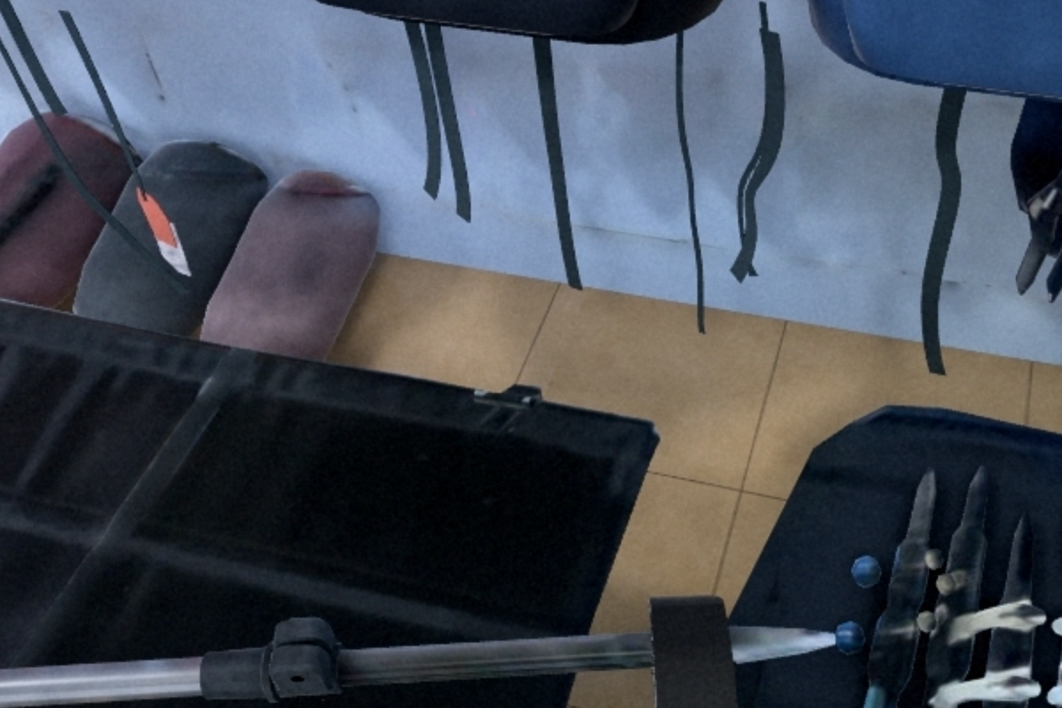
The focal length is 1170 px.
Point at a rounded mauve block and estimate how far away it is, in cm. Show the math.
Position in the image: (294, 252)
Edge pixels: (239, 241), (355, 298)
Size in the image = sqrt((355 - 239)**2 + (298 - 241)**2) = 129 px
Actual size ~ 15.5 cm
Depth = focal length * actual size / size in the image = 1170 * 15.5 / 129 = 140.6 cm
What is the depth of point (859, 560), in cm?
72.9
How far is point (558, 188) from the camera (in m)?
0.92
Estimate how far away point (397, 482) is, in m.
0.71
